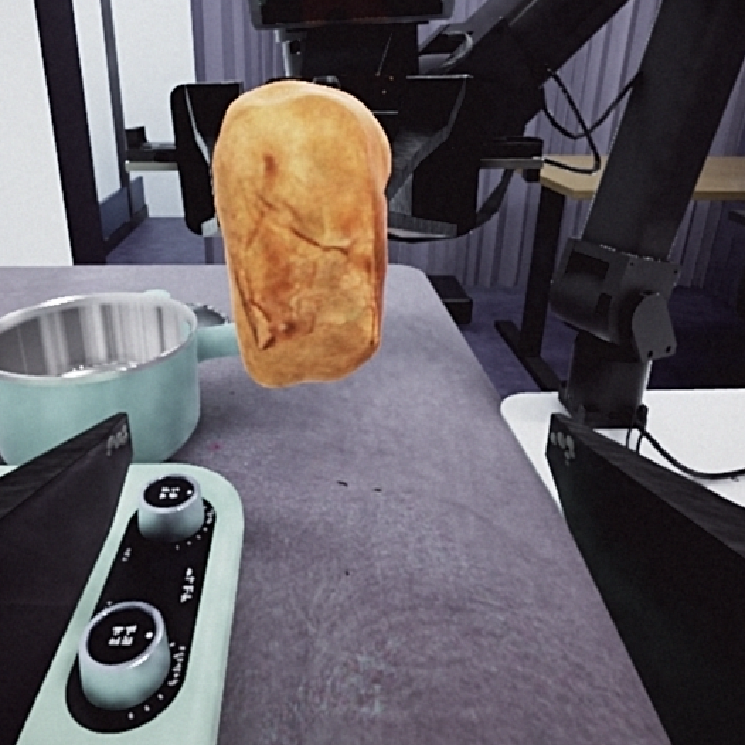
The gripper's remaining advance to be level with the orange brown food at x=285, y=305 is 5.1 cm.
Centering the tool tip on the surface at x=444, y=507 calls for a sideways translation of 7.9 cm right.
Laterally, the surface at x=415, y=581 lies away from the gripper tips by 5.1 cm right.
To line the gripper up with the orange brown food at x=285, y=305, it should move 1.4 cm left and 1.0 cm up.
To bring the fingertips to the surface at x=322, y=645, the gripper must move 0.5 cm left, 21.3 cm down and 12.6 cm forward.
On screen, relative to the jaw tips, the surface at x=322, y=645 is lower.
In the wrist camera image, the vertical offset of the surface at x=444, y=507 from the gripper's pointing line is 21.4 cm down.
